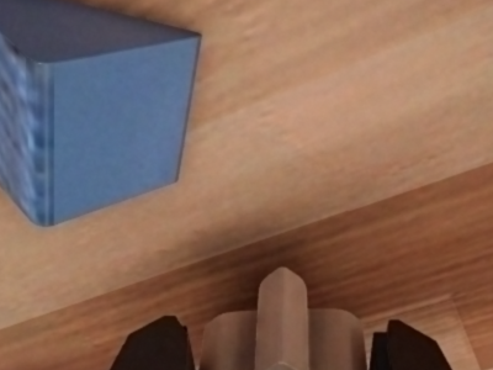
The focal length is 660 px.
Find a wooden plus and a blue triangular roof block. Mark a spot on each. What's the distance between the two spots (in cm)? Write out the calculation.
Wooden plus: at (279, 363), depth ~ 11.0 cm
Blue triangular roof block: at (46, 98), depth ~ 9.1 cm
Offset in the image plane ~ 5.0 cm
Depth offset = 11.0 - 9.1 = 1.9 cm
Distance = sqrt(offset in the image plane**2 + depth offset**2) = sqrt(5.0**2 + 1.9**2) = 5.3 cm
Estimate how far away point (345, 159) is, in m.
0.121
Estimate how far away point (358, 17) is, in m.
0.103
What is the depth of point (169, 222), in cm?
13.2
